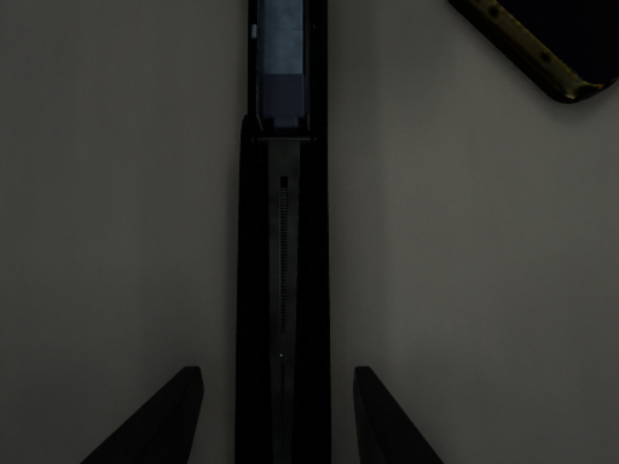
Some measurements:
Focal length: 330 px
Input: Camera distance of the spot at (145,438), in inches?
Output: 2.6 in
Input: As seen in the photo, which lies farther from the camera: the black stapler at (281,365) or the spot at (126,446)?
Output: the black stapler at (281,365)
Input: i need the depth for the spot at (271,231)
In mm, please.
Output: 98 mm
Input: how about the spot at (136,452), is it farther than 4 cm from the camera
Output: yes
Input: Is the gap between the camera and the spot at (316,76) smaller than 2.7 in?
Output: no
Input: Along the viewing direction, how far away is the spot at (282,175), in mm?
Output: 101 mm
